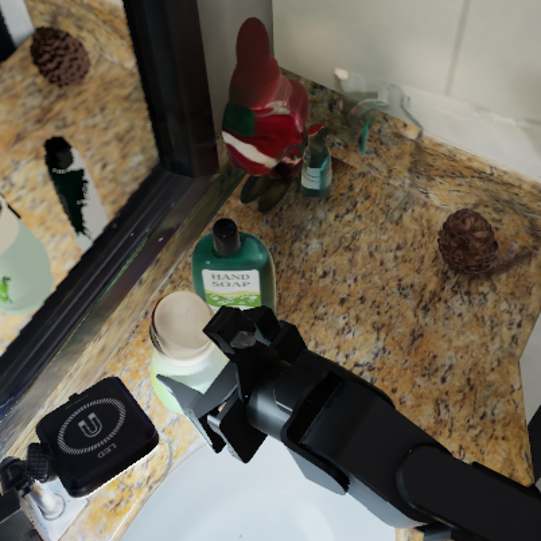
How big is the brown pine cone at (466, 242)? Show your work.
Actual span ≈ 6.7 cm
Edges: (454, 212), (478, 271)
Span in the image = sqrt((478 - 454)^2 + (271 - 212)^2) = 64 px
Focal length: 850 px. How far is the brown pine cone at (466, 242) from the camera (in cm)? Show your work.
Distance = focal length * actual span / span in the image = 850 * 6.7 / 64 = 89.0 cm
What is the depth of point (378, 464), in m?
0.607
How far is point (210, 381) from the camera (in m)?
0.735
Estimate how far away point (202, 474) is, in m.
0.864
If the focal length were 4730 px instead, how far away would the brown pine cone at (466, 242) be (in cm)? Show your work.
Distance = focal length * actual span / span in the image = 4730 * 6.7 / 64 = 495.2 cm
